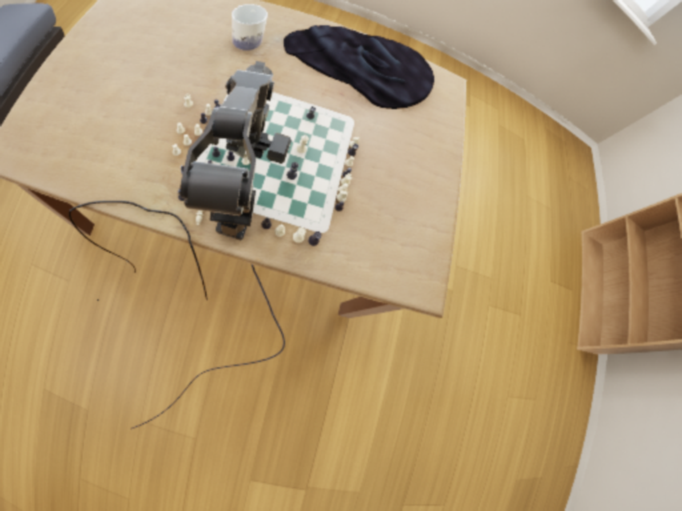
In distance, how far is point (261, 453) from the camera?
130.0cm

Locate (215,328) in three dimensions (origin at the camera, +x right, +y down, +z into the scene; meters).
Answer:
(-0.537, 0.310, 1.375)

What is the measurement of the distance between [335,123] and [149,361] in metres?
1.201

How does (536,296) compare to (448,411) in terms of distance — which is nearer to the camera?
(448,411)

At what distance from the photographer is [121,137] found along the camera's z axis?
0.712 meters

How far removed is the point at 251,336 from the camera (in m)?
1.410

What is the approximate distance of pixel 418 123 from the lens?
0.963 metres

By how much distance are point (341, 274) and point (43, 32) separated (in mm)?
2159

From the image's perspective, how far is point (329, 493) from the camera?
52.30 inches

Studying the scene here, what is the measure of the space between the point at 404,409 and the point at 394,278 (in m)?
0.986

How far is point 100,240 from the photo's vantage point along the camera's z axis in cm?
130.2

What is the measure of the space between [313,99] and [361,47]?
0.260 metres

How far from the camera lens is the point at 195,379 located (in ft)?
4.265

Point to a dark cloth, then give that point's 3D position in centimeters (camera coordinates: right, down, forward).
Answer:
(341, 60), at (0.2, -58.5, 91.5)

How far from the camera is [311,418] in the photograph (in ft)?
4.577

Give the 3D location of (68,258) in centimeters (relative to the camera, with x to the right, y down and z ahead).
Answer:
(-125.8, 1.5, 123.6)

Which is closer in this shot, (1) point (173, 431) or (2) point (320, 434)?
(1) point (173, 431)
